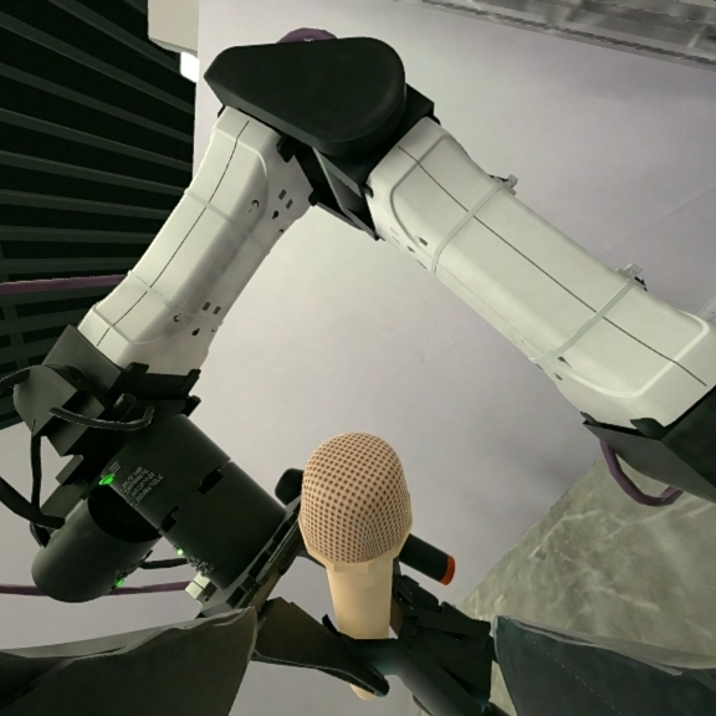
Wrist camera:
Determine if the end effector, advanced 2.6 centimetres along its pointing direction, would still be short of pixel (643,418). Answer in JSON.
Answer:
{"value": true}
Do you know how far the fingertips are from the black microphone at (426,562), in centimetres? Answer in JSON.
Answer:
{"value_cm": 31.6}
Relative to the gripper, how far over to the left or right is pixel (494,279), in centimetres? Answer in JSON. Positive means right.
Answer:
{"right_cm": 6.6}
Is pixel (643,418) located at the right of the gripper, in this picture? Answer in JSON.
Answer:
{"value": true}
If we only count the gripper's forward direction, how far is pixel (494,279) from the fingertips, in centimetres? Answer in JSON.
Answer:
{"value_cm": 7.3}
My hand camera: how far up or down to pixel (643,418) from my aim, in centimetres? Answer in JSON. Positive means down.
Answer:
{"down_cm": -4.6}
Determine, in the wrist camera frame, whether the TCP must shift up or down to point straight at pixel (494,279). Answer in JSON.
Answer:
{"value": "up"}
